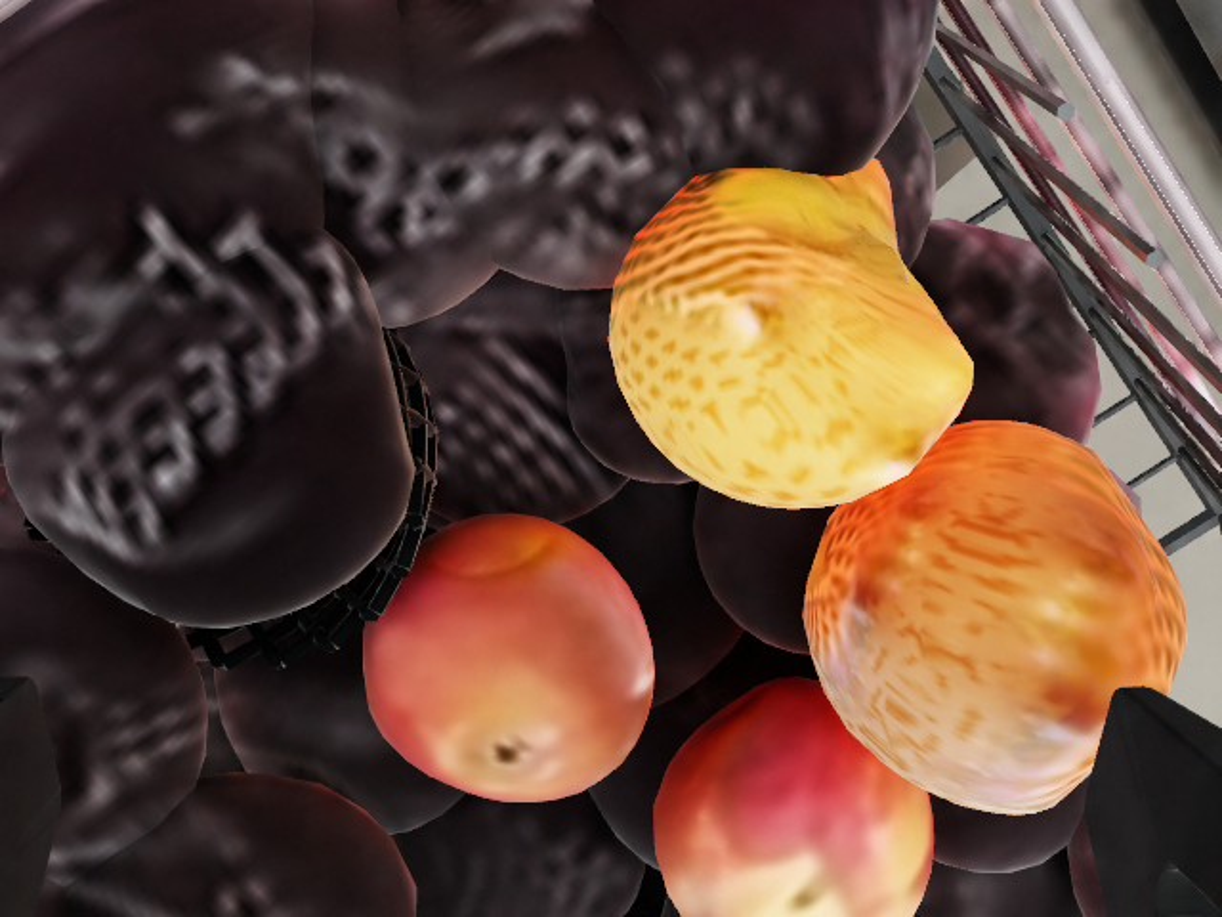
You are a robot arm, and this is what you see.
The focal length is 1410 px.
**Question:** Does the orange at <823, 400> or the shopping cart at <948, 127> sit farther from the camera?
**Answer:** The shopping cart

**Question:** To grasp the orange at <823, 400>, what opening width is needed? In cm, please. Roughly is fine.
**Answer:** ~7 cm

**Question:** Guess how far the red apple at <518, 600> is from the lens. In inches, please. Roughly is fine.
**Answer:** ~13 in

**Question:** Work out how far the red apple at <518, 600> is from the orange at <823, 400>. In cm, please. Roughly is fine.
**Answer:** ~10 cm

